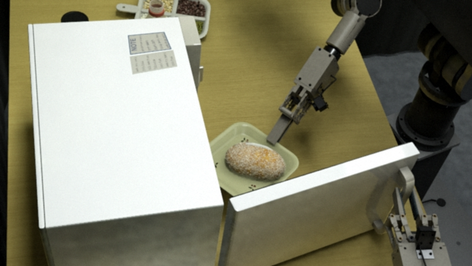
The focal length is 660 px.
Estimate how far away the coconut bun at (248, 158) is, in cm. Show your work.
Real size ≈ 11.1 cm
Edge pixels: (225, 153), (285, 168)
Size in pixels = √((285 - 225)² + (168 - 153)²) = 62 px
Depth = focal length · real size / size in pixels = 660 · 11.1 / 62 = 118.2 cm
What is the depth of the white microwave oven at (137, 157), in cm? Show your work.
Real size ≈ 26.2 cm
Edge pixels: (35, 163), (211, 153)
Size in pixels = √((211 - 35)² + (163 - 153)²) = 176 px
Depth = focal length · real size / size in pixels = 660 · 26.2 / 176 = 98.2 cm
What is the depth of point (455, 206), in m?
1.954
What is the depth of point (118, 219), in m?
0.945
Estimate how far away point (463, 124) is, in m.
2.584
